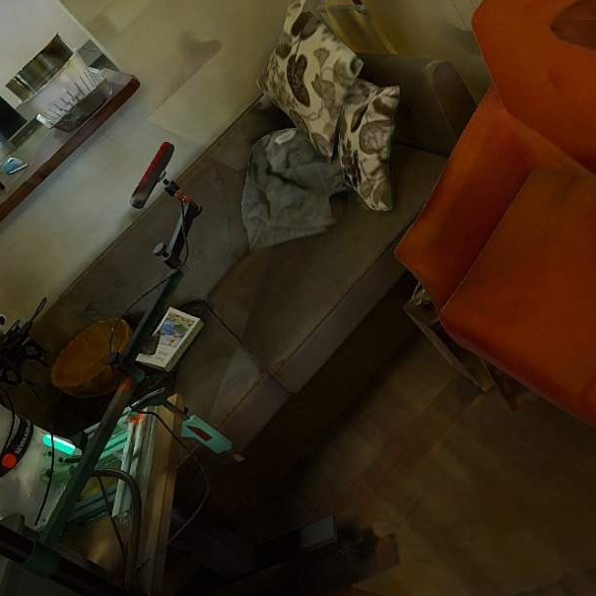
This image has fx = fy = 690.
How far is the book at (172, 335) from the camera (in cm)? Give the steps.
True span ≈ 19.6 cm
Edge pixels: (152, 367), (187, 314)
Span in the image = √((187 - 152)² + (367 - 314)²) = 64 px
Distance = focal length × true span / span in the image = 690 × 19.6 / 64 = 211.3 cm
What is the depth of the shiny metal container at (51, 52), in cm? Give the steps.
True span ≈ 22.8 cm
Edge pixels: (15, 94), (66, 43)
Span in the image = √((66 - 15)² + (94 - 43)²) = 72 px
Distance = focal length × true span / span in the image = 690 × 22.8 / 72 = 218.5 cm
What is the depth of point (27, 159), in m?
2.360
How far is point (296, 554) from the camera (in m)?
1.824
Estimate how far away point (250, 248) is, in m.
2.366
